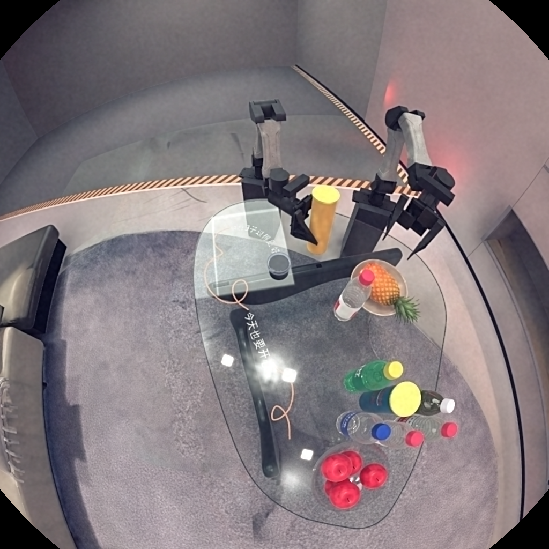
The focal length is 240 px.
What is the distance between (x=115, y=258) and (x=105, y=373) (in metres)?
0.685

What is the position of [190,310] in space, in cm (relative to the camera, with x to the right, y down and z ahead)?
(-39.9, 16.8, 107.8)

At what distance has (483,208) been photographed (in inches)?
38.78

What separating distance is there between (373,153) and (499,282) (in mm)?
1427

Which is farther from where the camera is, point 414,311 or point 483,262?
point 483,262

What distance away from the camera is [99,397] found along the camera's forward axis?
0.840 m

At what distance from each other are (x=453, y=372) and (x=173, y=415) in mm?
1326

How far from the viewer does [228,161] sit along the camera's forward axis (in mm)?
1669

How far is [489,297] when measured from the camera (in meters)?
1.028

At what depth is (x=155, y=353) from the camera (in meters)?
0.969

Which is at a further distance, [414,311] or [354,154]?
[354,154]

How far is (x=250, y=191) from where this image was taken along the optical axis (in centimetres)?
100.1

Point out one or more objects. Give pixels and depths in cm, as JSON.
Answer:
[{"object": "red fruit", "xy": [335, 472], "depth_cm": 36.5}, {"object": "blue capped bottle", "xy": [361, 427], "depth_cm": 37.0}, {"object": "green soda bottle", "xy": [374, 378], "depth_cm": 39.8}, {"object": "pineapple", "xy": [382, 283], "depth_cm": 61.6}, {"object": "yellow lidded chip can", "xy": [325, 214], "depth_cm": 59.4}, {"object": "small black cup", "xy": [282, 261], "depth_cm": 69.2}]

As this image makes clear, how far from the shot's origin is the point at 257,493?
67.6cm

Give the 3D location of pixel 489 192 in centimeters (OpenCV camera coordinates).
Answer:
(120.8, -45.9, 90.6)

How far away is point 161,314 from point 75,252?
93.9 cm

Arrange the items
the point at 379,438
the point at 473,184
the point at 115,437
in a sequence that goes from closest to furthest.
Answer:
the point at 379,438, the point at 115,437, the point at 473,184

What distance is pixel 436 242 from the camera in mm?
1288
